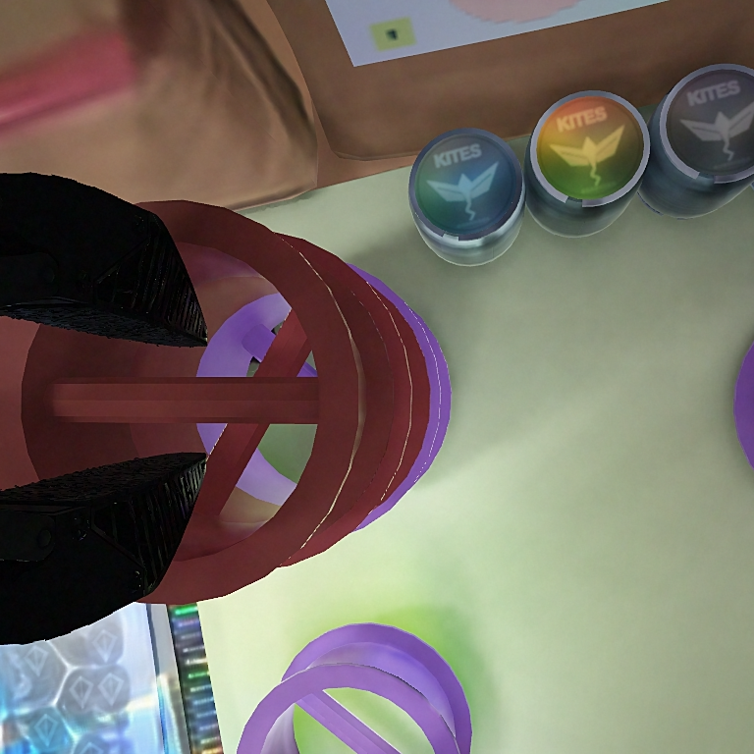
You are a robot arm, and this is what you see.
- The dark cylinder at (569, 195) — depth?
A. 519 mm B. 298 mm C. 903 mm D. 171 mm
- B
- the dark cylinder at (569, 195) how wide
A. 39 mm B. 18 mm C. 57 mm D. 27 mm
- C
